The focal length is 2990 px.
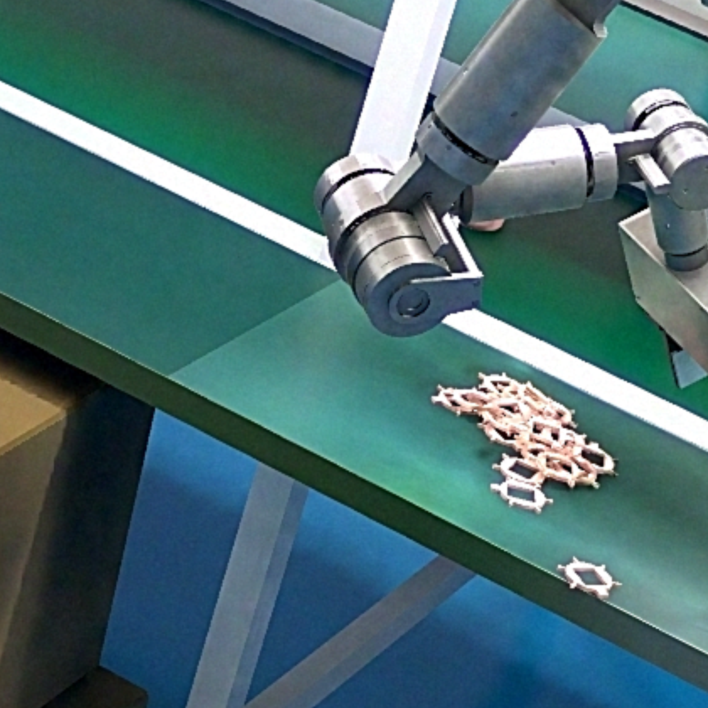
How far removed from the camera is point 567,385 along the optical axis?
2.627 m

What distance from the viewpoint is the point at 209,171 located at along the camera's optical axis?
284.9 cm

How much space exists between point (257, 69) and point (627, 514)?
0.860 meters

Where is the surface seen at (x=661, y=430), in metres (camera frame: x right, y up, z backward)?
(0.266, -0.066, -2.597)

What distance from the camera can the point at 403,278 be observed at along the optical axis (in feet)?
6.764

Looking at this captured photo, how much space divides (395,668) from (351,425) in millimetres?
1217

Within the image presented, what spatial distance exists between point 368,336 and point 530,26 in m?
0.626

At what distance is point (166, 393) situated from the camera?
2.441 metres

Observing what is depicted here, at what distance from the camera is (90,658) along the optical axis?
275.0 cm

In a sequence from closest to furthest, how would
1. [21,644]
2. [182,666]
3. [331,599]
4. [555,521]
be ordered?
[555,521]
[21,644]
[182,666]
[331,599]

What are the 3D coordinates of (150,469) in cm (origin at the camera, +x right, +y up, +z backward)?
(-26.4, -15.0, -389.0)

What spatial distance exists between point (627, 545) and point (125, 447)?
0.484 metres

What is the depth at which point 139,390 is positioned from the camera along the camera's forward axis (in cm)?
245.3

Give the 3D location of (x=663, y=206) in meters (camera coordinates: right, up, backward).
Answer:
(0.236, 0.113, -2.285)

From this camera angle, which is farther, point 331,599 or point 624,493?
point 331,599

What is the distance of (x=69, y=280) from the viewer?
8.351 ft

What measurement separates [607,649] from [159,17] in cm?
109.8

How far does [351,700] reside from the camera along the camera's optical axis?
353.4 cm

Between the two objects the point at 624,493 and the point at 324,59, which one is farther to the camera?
the point at 324,59

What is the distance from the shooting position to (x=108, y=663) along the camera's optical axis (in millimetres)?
3463

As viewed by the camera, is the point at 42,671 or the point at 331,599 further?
the point at 331,599

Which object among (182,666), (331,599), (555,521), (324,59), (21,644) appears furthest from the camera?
(331,599)

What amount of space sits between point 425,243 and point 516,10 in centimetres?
17.4
